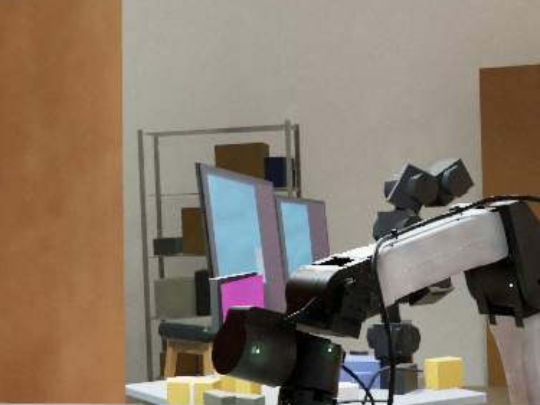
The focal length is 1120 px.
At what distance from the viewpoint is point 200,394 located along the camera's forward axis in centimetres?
278.7

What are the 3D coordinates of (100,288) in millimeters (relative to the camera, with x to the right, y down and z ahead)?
(-208, 105, 1352)

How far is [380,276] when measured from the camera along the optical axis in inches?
43.82

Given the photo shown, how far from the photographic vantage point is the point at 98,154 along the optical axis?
4.439ft

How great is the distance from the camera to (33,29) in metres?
1.159

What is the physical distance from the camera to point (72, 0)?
127.0cm

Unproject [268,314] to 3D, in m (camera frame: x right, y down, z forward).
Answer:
(-0.002, 0.106, 1.056)

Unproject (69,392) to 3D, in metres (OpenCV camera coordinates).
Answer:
(-0.227, 0.216, 1.247)

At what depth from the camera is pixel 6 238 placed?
3.566 ft

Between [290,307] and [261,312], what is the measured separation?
7.9 centimetres

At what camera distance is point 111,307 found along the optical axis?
139.3cm

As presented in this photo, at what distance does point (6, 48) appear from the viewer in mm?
1091

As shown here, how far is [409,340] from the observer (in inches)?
116.99
